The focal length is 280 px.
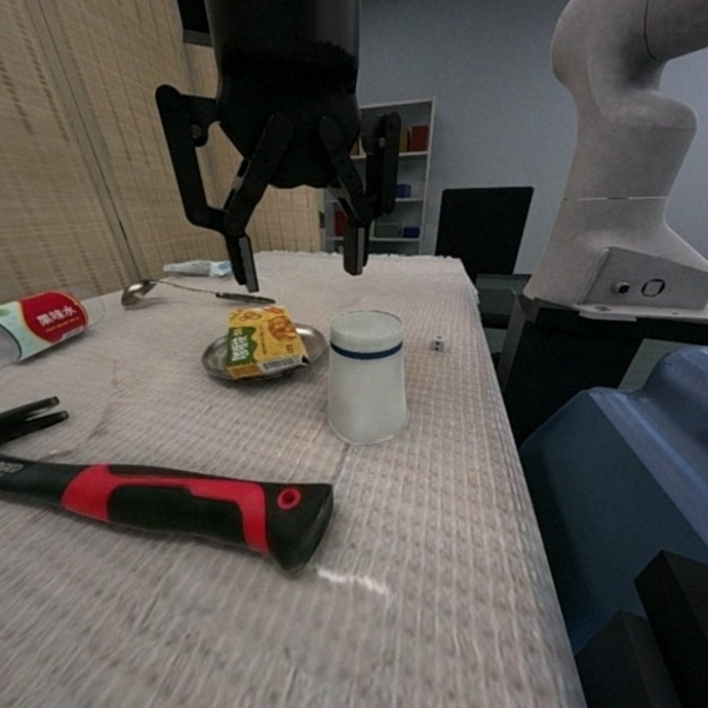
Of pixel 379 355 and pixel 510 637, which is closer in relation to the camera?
pixel 510 637

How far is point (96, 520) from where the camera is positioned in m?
0.163

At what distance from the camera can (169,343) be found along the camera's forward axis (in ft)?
1.187

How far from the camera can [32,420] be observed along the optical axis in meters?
0.222

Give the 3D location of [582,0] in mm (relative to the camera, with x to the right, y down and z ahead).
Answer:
(272, -423, 310)

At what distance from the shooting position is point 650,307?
0.363 metres

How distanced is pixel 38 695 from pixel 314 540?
110 mm

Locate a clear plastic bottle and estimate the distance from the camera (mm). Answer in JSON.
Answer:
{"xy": [51, 321], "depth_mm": 337}

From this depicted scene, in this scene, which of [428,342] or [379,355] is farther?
[428,342]

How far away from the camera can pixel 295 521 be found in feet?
0.452

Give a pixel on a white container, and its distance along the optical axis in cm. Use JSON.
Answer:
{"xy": [372, 359], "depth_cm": 18.5}

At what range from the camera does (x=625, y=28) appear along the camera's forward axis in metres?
0.284

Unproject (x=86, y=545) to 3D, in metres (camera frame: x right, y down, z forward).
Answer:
(-0.144, 0.102, 0.152)

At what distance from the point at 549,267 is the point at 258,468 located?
46.5cm

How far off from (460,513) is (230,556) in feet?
0.416

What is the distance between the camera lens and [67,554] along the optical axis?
0.148 metres

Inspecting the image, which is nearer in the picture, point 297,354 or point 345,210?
point 345,210

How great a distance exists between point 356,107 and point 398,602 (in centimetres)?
26.1

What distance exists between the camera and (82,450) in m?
0.207

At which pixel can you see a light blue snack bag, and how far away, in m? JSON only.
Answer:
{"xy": [184, 271], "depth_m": 0.669}

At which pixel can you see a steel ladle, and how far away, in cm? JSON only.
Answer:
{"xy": [136, 293], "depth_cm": 51.3}
